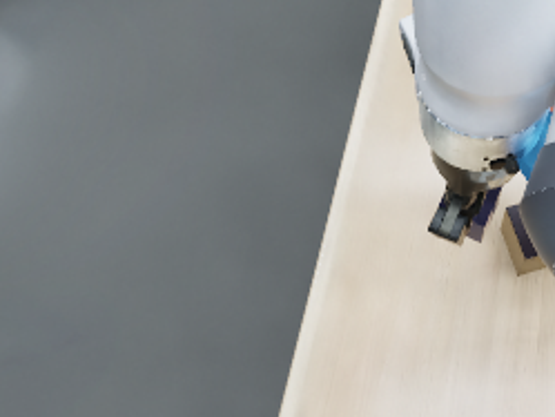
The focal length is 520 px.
how far away is the spot at x=460, y=18 from the camera in this shot
Measure in centimeters. Just the number.
21
Check: the spot at x=330, y=228 nearer than 100 cm to camera? True or false?
true
Where along the depth axis is the spot at x=380, y=366, counting from the camera (centimeters)? Just the number.
58
Along the viewing direction, how far away is the spot at x=507, y=259 (centimeters)? Just the number.
58
Please report the distance between the lens and the spot at x=232, y=85. Measure in centimeters. Just the number.
214
